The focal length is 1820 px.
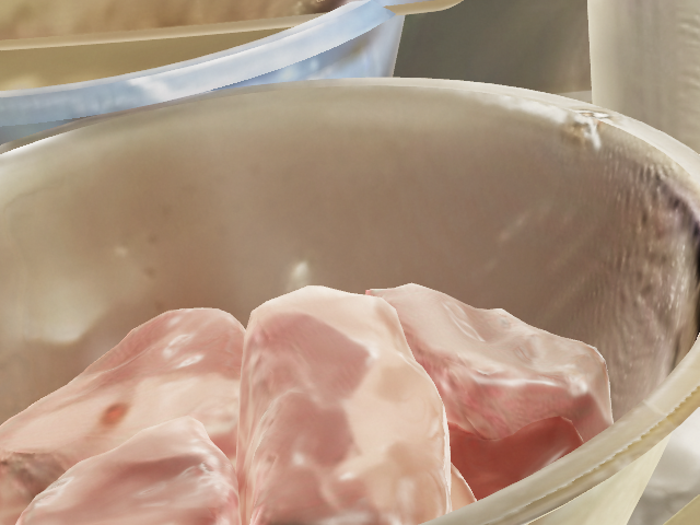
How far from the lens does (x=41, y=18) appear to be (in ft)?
1.99

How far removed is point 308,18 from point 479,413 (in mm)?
204

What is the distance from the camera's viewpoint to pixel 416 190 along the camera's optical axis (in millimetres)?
554

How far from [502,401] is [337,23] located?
7.27 inches

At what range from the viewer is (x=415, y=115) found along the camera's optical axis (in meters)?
0.55

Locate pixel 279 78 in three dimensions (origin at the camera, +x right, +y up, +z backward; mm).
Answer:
(-23, 60, -596)

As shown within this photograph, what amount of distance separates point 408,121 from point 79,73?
164mm

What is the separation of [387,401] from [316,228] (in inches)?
6.83

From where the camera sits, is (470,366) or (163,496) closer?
(163,496)

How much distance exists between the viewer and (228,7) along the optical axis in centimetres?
60.5

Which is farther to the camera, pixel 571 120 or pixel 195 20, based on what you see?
pixel 195 20

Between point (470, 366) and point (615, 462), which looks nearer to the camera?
point (615, 462)

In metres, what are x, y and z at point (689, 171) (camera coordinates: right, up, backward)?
(0.088, 0.024, -0.471)

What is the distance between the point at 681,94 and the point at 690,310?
0.426 feet

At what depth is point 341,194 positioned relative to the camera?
0.56 metres

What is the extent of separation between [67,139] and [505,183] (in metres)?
0.14

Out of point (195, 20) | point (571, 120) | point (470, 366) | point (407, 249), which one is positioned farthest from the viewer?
point (195, 20)

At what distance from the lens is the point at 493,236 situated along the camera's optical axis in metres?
0.54

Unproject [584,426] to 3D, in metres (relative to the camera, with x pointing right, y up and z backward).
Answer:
(0.060, -0.041, -0.461)

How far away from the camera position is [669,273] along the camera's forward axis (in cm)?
47.1

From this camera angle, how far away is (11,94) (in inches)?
22.35

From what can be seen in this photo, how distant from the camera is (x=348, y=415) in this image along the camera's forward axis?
0.39m

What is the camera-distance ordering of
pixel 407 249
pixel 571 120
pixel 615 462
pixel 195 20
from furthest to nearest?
pixel 195 20
pixel 407 249
pixel 571 120
pixel 615 462
